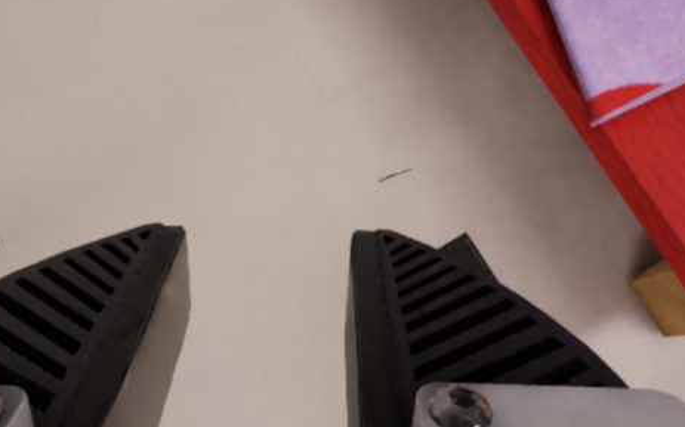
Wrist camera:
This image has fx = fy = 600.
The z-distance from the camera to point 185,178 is 0.387m.
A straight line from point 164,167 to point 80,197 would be 0.056m long.
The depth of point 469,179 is 0.393m.
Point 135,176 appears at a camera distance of 0.386m.
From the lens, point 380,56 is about 0.412m away.
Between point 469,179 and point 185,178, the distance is 0.185m.
